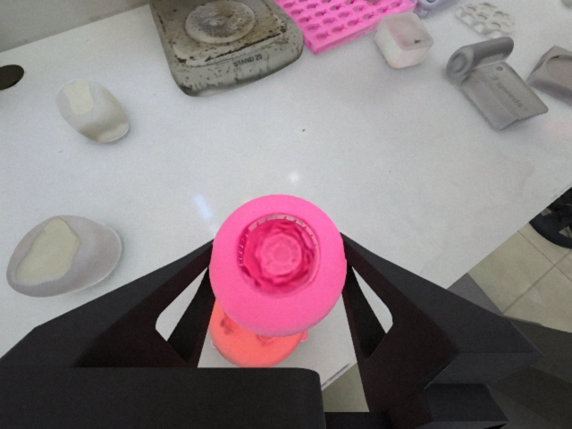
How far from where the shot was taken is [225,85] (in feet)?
0.758

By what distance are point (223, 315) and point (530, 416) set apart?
740 millimetres

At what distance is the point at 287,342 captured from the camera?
124mm

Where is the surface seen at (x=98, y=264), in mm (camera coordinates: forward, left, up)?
(149, 163, -44)

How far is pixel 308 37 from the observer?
0.256 meters

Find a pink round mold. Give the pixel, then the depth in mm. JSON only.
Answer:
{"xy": [264, 239], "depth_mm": 106}

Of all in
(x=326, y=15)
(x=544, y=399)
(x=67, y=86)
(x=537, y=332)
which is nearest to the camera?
(x=67, y=86)

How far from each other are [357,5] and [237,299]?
454 millimetres

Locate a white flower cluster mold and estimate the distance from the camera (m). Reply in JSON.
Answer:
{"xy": [492, 28], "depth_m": 0.265}

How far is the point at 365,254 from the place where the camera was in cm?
7.6

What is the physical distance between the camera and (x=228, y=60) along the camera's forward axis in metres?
0.228

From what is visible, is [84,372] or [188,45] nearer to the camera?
[84,372]

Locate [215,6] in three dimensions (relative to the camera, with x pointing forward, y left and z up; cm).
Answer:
(26.0, 10.7, 31.6)

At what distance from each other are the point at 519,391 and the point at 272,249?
2.010 ft

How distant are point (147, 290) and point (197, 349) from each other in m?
0.049

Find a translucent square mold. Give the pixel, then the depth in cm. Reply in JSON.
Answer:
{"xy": [394, 31], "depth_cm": 24.2}

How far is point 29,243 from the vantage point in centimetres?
14.4

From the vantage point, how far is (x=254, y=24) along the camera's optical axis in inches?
9.73

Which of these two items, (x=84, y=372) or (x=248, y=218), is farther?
(x=248, y=218)

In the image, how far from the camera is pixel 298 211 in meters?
0.101
